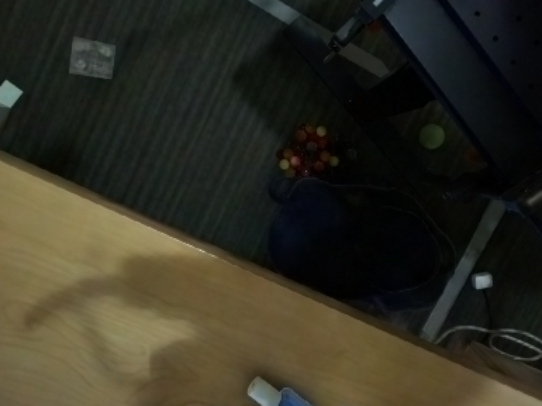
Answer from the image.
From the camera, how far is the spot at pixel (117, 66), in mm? 1051
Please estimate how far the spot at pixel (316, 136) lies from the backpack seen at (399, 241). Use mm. 355
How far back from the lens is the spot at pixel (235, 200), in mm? 1109
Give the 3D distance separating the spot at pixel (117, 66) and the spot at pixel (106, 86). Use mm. 61
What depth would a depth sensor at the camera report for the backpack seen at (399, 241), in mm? 939
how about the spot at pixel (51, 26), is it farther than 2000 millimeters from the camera No.
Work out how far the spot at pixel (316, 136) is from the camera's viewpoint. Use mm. 1053
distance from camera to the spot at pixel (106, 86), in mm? 1059
